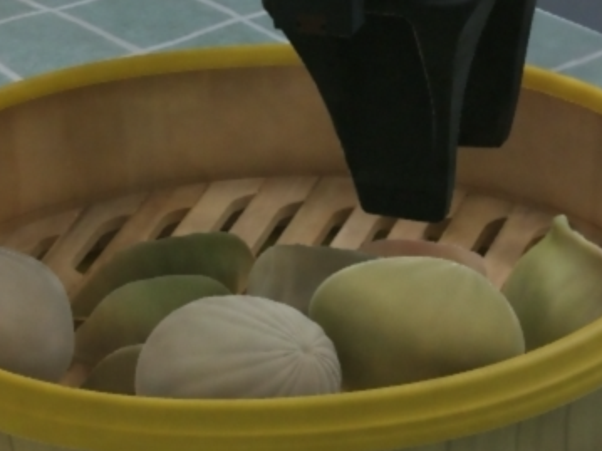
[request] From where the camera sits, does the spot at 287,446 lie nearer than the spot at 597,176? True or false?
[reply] true
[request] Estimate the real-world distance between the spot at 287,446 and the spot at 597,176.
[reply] roughly 19.2 cm
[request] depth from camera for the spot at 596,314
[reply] roughly 106.7 cm
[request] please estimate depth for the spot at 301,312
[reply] roughly 107.2 cm
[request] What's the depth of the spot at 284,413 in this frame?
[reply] roughly 97.9 cm
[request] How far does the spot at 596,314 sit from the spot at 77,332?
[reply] roughly 13.0 cm
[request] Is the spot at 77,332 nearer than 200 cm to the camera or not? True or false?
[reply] true
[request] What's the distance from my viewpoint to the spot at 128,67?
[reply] roughly 116.5 cm
